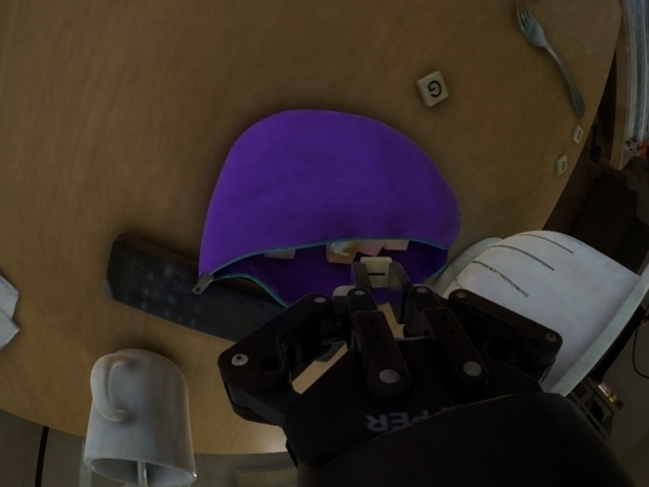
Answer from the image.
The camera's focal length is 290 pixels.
How far does the camera sit from the silver fork at 533,37?
a: 15cm b: 7cm c: 32cm

a

If I'm looking through this camera, how far away is the white mug at 127,435?
a: 12cm b: 6cm

a

What's the distance from my viewpoint to the spot at 93,62?
a: 2cm b: 19cm c: 4cm d: 9cm

d

What distance is the spot at 301,180 from the camera at?
a: 13cm b: 42cm c: 23cm

a

I'd like the distance from the camera to the spot at 306,3.
a: 11cm b: 3cm c: 6cm d: 2cm

a

the depth at the spot at 145,83?
a: 22cm b: 5cm c: 44cm d: 11cm

d

